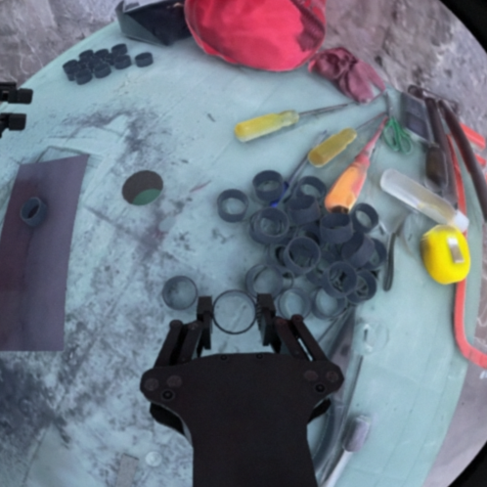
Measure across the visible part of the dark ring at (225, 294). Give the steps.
True size ≈ 3.0 cm
Opposite edges: (234, 289), (234, 335)
Apparent size = 335 − 289 = 46 px
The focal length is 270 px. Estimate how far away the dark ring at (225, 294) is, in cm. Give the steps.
Depth = focal length × true size / apparent size = 270 × 3.0 / 46 = 17.6 cm
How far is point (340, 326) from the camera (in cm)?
22.7
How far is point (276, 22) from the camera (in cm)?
26.3
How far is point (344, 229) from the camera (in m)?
0.213
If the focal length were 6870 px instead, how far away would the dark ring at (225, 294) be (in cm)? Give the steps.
Depth = focal length × true size / apparent size = 6870 × 3.0 / 46 = 448.0 cm
